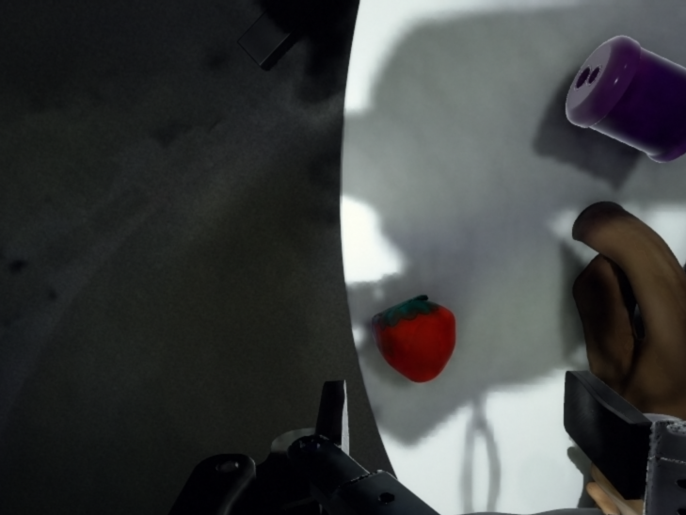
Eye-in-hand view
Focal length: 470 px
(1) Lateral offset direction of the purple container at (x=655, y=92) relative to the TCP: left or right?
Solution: right
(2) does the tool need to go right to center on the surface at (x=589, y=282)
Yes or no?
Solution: yes
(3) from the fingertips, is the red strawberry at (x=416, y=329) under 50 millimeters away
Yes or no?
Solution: no
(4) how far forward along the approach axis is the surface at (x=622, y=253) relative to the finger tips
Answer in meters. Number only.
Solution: 0.093
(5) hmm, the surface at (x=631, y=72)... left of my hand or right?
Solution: right
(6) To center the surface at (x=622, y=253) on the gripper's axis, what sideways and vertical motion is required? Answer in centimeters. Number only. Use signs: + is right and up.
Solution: (11.1, 3.4)
